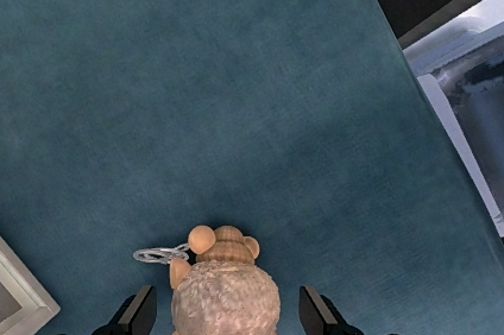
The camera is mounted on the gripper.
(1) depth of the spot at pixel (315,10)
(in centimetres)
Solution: approximately 16.3 cm
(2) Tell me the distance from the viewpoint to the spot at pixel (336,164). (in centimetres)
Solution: approximately 17.5 cm
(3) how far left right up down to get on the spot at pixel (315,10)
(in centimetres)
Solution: right: 5.7 cm; up: 18.1 cm
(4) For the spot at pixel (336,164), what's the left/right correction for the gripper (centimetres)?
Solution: right: 7.6 cm
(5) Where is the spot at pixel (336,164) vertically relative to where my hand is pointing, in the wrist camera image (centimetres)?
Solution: up: 8.0 cm
